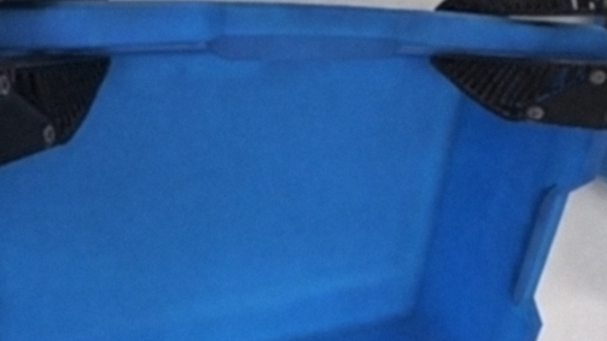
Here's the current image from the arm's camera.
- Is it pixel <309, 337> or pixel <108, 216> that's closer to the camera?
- pixel <108, 216>
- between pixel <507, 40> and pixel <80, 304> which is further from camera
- pixel <80, 304>
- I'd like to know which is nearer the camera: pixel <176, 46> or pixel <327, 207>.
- pixel <176, 46>
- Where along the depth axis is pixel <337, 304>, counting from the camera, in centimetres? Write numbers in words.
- thirty-five centimetres
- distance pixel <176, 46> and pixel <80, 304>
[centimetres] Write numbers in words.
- fifteen centimetres
